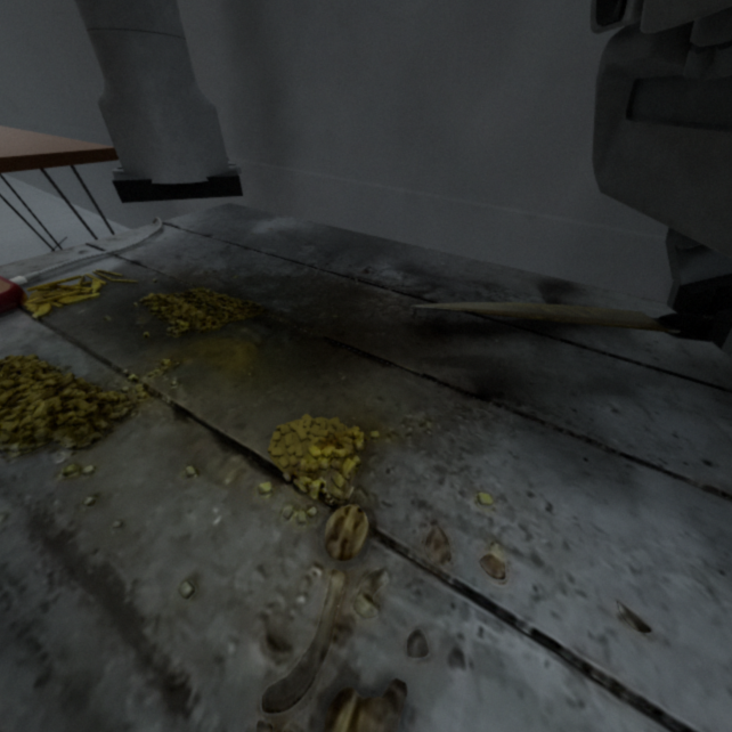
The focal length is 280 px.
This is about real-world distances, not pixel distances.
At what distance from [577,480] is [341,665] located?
0.117 meters

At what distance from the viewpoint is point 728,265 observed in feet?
0.509

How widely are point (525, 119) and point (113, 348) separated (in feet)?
1.683

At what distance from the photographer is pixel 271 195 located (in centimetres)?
66.1

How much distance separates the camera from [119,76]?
338 millimetres

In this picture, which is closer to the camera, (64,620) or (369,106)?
(64,620)

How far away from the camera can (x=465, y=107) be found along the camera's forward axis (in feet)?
1.378

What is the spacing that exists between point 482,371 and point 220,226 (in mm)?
340

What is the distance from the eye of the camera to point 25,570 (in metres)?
0.076

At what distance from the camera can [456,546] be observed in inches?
3.96

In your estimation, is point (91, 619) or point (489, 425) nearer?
point (91, 619)

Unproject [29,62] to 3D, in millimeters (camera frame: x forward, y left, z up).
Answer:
(905, 1141, 1003)

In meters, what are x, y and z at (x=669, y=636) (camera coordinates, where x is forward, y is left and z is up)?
(0.090, -0.092, -0.085)

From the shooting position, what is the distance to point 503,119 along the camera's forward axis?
1.337 feet

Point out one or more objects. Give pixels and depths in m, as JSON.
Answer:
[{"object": "kitchen knife", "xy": [696, 325], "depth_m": 0.150}]

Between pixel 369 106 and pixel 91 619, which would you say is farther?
pixel 369 106

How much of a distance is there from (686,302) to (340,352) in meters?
0.177

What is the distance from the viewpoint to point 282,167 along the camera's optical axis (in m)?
0.610
